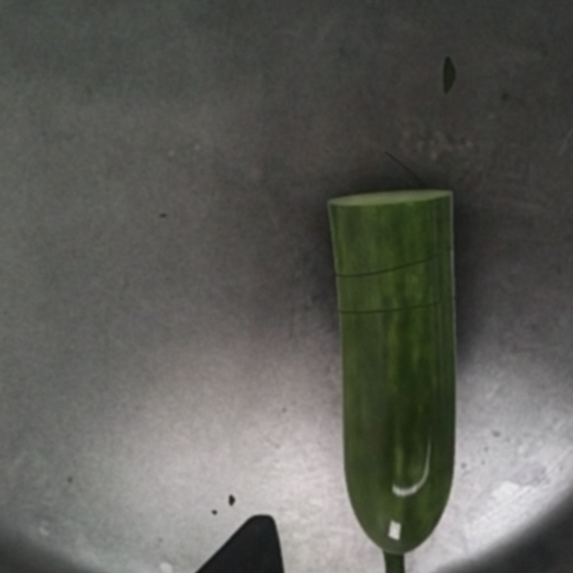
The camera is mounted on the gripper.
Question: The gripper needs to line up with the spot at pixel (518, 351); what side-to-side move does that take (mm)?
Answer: Roughly 23 millimeters right.

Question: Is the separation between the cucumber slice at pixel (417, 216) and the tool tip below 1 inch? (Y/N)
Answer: N

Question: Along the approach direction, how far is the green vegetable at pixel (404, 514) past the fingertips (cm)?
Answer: Roughly 2.1 centimeters.

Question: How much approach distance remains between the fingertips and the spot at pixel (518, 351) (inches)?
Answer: Estimated 1.9 inches.

